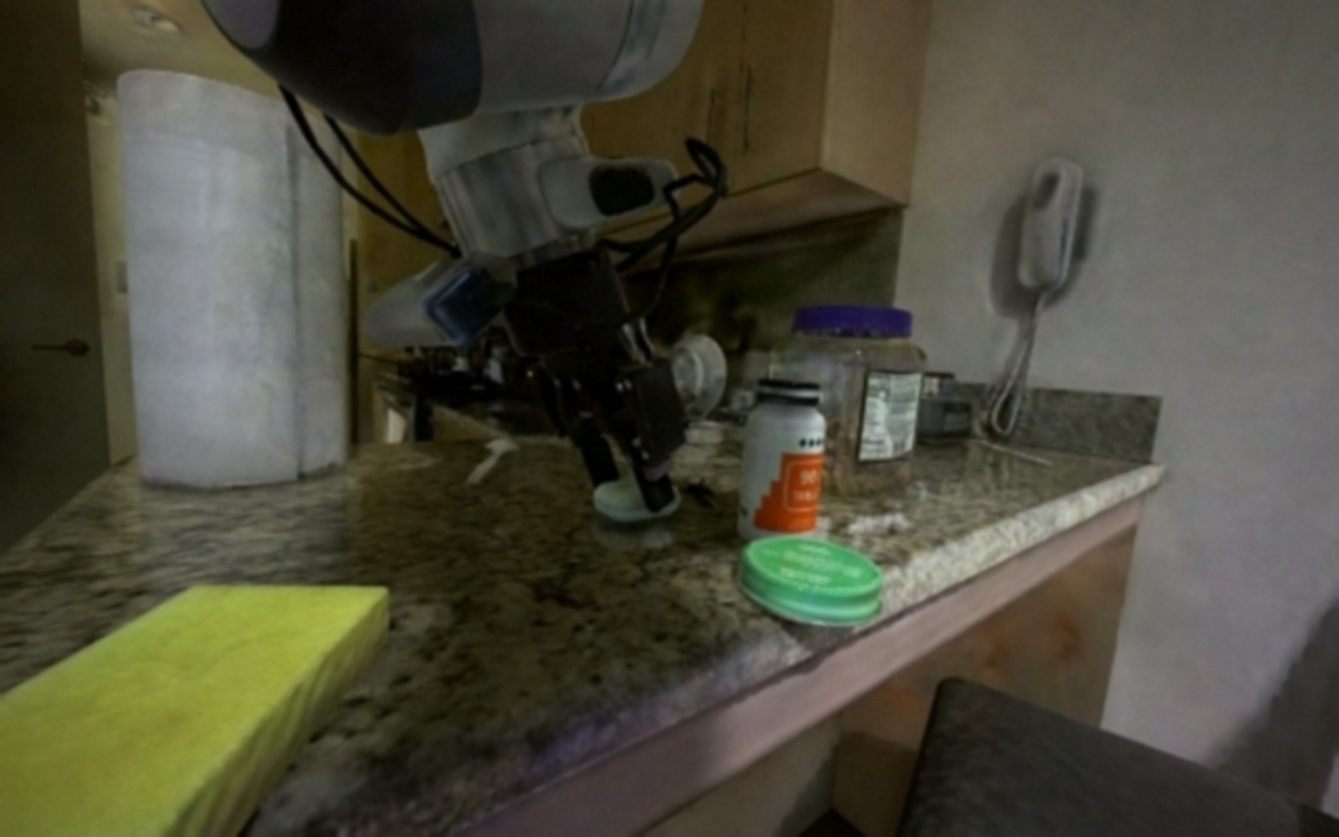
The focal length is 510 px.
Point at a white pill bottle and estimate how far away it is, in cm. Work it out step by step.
Pixel: (779, 501)
Edges: (742, 470), (819, 477)
Apparent span = sqrt((819 - 742)**2 + (477 - 470)**2) = 77 px
Real span ~ 4.8 cm
Distance from the camera = focal length * real span / apparent span = 510 * 4.8 / 77 = 31.8 cm
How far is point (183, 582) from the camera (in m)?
0.23
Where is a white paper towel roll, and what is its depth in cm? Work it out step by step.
Pixel: (260, 352)
Edges: (226, 83), (247, 484)
Apparent span = sqrt((247 - 226)**2 + (484 - 83)**2) = 402 px
Real span ~ 27.9 cm
Distance from the camera = focal length * real span / apparent span = 510 * 27.9 / 402 = 35.4 cm
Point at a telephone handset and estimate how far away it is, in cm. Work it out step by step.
Pixel: (1045, 266)
Edges: (1033, 288), (1053, 157)
Apparent span = sqrt((1053 - 1033)**2 + (288 - 157)**2) = 133 px
Real span ~ 21.3 cm
Distance from the camera = focal length * real span / apparent span = 510 * 21.3 / 133 = 81.7 cm
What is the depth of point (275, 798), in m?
0.13
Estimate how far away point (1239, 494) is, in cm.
72.4
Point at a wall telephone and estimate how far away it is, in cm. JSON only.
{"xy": [1070, 208], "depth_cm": 84.9}
